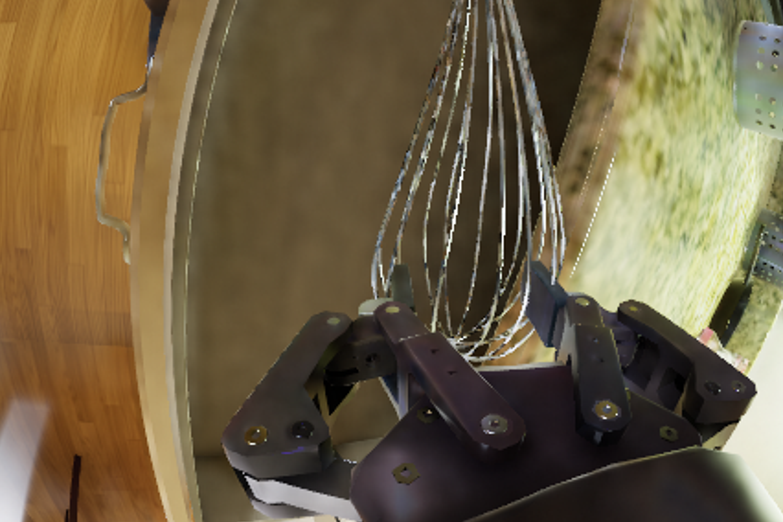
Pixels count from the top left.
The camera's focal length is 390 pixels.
**Question:** I need to know whether the steel utensil holder near (747, 45) is less than 200 millimetres from the hand's fingertips. Yes or no?
**Answer:** No

